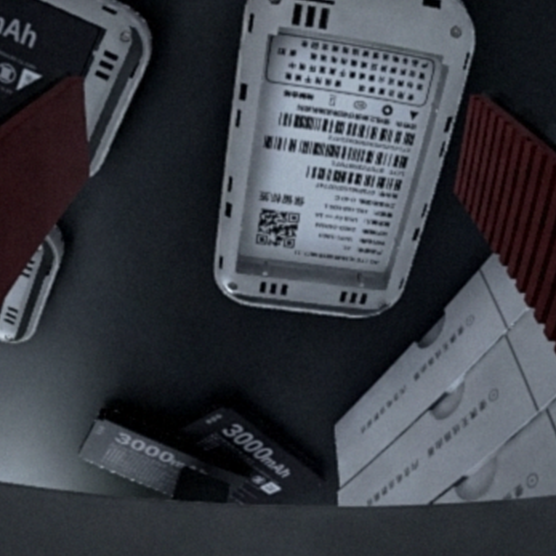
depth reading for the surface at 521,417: 168 mm
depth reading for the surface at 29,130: 82 mm
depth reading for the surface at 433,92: 159 mm
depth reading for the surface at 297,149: 169 mm
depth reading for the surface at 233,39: 172 mm
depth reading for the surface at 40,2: 149 mm
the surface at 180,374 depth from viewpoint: 255 mm
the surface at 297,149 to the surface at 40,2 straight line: 88 mm
